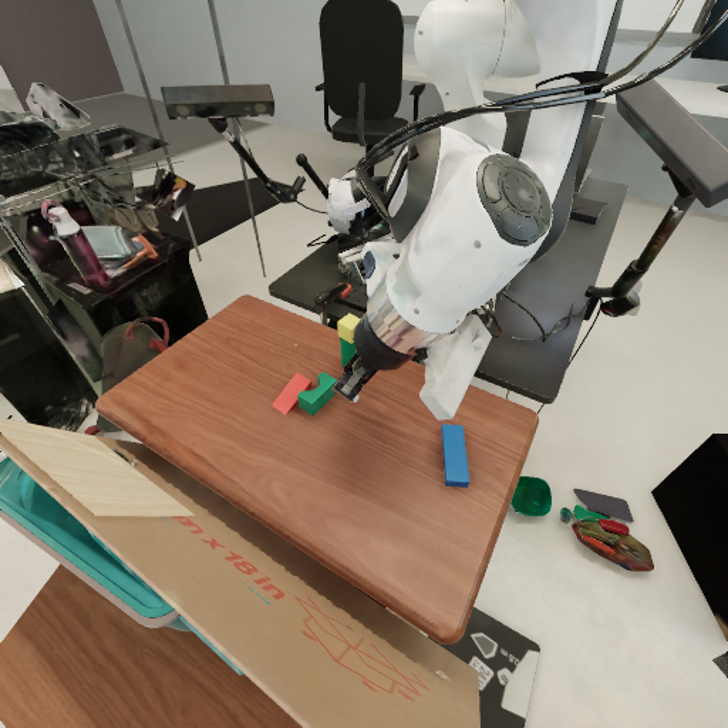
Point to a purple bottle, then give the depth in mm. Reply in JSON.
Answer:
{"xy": [77, 249], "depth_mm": 1259}

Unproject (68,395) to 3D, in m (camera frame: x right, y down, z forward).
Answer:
(-1.076, 0.117, 1.457)

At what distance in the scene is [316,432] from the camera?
0.577 m

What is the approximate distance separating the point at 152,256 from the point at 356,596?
1407 millimetres

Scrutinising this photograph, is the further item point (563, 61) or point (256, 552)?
point (256, 552)

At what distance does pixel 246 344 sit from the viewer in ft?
2.330

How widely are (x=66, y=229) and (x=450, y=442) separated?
1330 mm

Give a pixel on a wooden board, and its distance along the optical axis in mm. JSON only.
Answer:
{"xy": [100, 481], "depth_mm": 452}

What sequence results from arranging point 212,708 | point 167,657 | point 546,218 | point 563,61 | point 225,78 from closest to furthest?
point 546,218 → point 563,61 → point 212,708 → point 167,657 → point 225,78

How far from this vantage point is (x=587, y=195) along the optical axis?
1179mm

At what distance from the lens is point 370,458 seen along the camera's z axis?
0.548 m

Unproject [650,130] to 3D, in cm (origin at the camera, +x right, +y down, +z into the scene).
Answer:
(30.5, -24.9, 42.5)

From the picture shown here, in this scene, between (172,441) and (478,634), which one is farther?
(478,634)

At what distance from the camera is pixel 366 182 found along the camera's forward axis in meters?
0.359

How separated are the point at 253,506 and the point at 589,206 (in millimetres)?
1124

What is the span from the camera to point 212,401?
61.7 centimetres

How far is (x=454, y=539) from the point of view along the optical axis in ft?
1.546

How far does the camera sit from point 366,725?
0.957 ft

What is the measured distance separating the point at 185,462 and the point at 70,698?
292 millimetres
